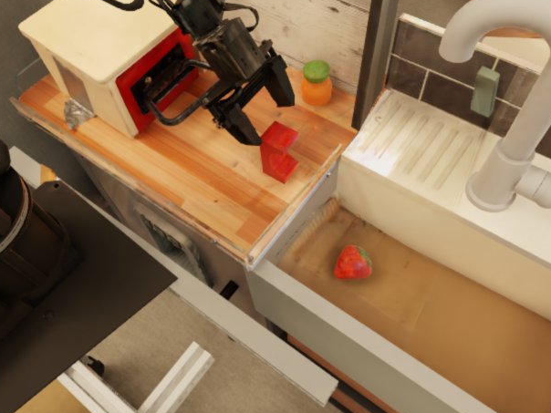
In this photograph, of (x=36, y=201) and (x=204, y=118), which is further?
(x=204, y=118)

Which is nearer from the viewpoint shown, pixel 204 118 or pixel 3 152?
pixel 3 152

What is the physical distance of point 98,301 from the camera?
392mm

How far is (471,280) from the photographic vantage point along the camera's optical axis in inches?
21.87

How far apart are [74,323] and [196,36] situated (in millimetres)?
267

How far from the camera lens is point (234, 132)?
46.6 centimetres

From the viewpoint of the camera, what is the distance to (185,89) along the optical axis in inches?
23.58

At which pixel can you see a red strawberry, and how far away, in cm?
(353, 269), 53.7 cm

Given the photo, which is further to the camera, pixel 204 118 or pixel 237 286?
pixel 237 286

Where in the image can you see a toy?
(312, 95)

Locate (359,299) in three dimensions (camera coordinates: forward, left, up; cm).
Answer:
(55.9, -10.0, -11.0)

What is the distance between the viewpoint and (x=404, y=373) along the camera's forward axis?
0.418 m

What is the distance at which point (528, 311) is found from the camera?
52.7 centimetres

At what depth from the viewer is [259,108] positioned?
1.885 ft

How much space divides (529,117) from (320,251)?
0.285 meters

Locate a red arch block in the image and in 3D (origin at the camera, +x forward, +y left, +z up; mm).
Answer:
(285,163), at (513, -10, 47)

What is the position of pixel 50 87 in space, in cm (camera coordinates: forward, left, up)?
(61.6, 29.7, 15.8)

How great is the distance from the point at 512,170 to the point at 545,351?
0.212 meters

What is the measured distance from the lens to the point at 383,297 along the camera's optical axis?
55.8cm

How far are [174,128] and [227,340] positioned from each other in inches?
21.40
